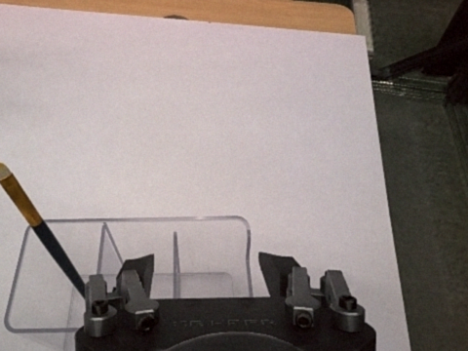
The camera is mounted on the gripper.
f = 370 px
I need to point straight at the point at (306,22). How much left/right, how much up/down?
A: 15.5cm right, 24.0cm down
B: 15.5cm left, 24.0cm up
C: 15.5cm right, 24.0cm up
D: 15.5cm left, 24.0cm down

C

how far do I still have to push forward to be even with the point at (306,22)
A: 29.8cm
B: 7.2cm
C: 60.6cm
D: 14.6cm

A

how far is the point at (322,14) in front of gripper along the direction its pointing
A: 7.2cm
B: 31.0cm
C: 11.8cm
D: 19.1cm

B

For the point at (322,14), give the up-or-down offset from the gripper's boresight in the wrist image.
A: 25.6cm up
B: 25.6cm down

A

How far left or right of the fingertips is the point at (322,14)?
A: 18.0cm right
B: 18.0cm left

A

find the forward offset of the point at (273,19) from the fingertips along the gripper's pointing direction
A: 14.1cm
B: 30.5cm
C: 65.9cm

B

